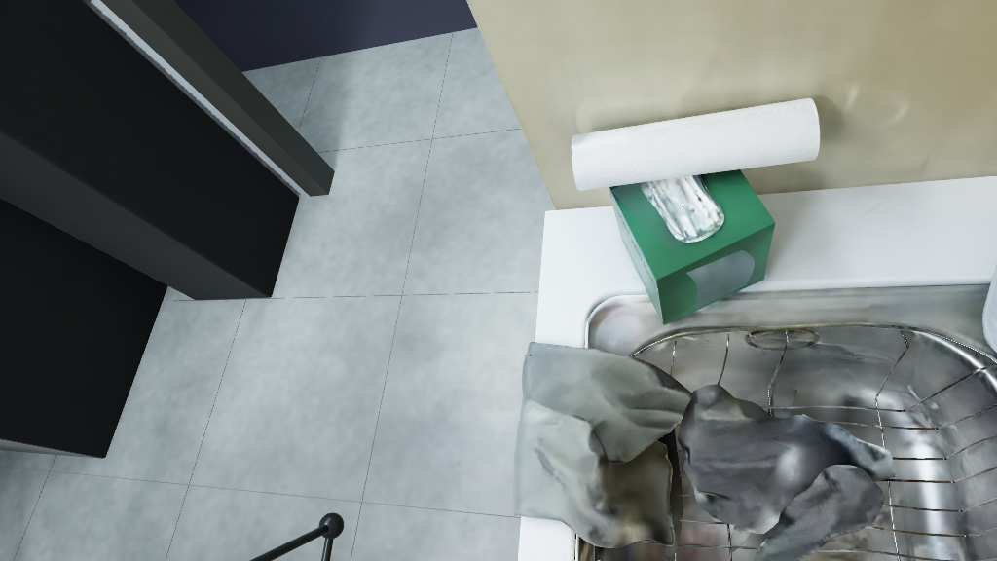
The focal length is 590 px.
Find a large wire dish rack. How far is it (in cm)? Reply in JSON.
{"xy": [841, 324], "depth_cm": 60.6}
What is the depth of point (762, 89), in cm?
53.7
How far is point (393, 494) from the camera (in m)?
1.562
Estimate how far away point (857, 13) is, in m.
0.456
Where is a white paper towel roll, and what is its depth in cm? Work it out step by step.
Pixel: (720, 136)
Edges: (572, 163), (819, 127)
Size in pixels = sqrt((819 - 572)**2 + (163 - 127)**2) = 250 px
Real size ~ 21.4 cm
Depth = focal length * real size / size in pixels = 590 * 21.4 / 250 = 50.5 cm
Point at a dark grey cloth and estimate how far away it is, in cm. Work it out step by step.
Pixel: (771, 488)
Edges: (759, 533), (799, 415)
Size in pixels = sqrt((799 - 759)**2 + (533 - 415)**2) = 125 px
Real size ~ 13.9 cm
Depth = focal length * real size / size in pixels = 590 * 13.9 / 125 = 65.6 cm
